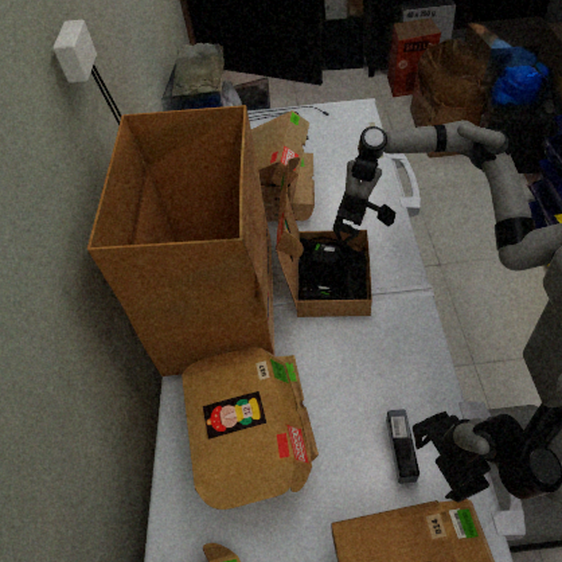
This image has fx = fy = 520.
The large open brown carton seen at (209, 233) appears at a camera distance of 160 cm.
The black power bank seen at (395, 420) is at a depth of 117 cm.
The z-distance from the camera to the point at (43, 89) is 108 cm.
